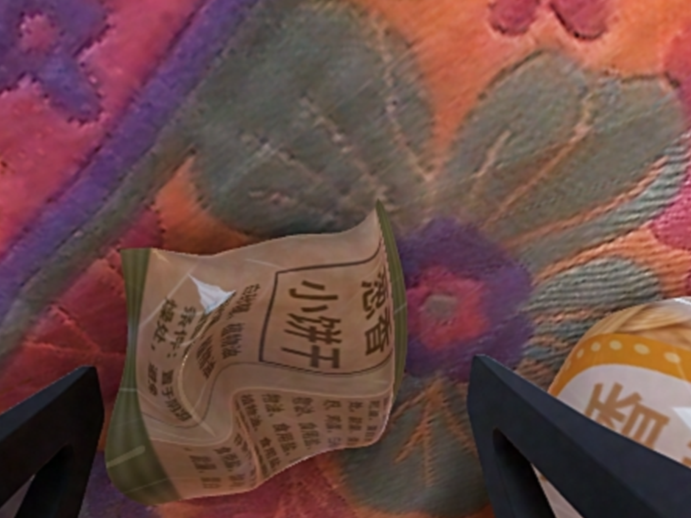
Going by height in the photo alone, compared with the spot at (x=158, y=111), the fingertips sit lower.
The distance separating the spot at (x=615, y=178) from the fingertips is 8.3cm.
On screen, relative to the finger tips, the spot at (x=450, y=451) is lower.
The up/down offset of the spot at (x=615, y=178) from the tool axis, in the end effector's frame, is 4.1cm up.
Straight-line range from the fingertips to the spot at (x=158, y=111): 6.3cm.
